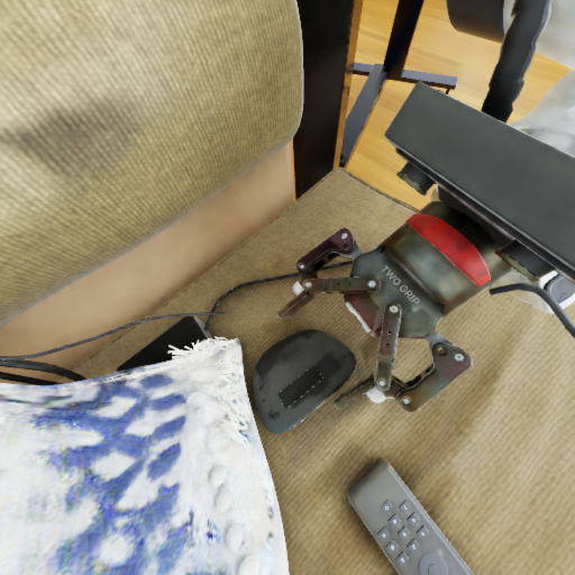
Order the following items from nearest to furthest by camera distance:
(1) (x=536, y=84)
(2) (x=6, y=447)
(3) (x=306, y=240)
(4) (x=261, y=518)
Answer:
(2) (x=6, y=447) < (4) (x=261, y=518) < (3) (x=306, y=240) < (1) (x=536, y=84)

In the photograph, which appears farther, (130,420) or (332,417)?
(332,417)

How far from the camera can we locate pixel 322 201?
34.6cm

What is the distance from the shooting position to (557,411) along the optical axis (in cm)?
20.8

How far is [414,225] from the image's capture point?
162 mm

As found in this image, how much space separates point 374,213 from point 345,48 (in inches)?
8.91

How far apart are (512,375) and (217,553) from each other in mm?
283

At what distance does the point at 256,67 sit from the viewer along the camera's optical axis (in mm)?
191

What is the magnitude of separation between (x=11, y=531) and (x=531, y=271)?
252mm

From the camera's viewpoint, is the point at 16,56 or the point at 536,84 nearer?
the point at 16,56

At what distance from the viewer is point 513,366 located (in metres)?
0.22

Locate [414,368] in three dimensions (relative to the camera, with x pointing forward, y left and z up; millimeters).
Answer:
(239, -133, -85)

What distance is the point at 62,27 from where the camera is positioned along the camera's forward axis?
0.409 feet

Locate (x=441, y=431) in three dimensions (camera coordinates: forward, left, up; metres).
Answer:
(0.217, -0.146, -0.137)

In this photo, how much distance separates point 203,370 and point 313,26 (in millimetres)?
452

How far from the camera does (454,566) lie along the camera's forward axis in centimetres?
17.1

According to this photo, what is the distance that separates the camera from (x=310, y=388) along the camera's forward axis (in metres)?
0.21

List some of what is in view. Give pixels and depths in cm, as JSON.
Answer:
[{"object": "black cable", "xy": [76, 379], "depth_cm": 19.9}]
